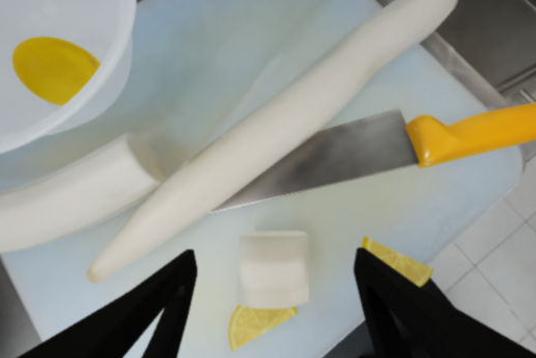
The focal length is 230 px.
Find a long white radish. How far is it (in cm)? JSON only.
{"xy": [26, 217], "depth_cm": 14.9}
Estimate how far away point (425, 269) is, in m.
0.18
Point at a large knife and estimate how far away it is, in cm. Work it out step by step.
Position in the image: (319, 160)
Endpoints: (392, 109), (404, 167)
Size in pixels = sqrt((404 - 392)**2 + (167 - 109)**2) = 59 px
True size ~ 5.1 cm
Depth = focal length * true size / size in pixels = 230 * 5.1 / 59 = 19.9 cm
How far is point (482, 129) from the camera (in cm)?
17.7
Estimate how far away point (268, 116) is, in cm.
15.9
